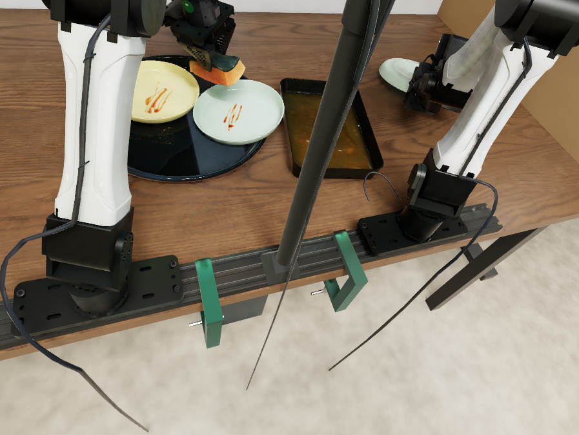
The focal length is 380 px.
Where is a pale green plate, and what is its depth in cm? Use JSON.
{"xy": [256, 120], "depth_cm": 78.8}
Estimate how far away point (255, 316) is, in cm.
129.8
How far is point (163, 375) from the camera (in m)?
1.147
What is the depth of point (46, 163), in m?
0.658
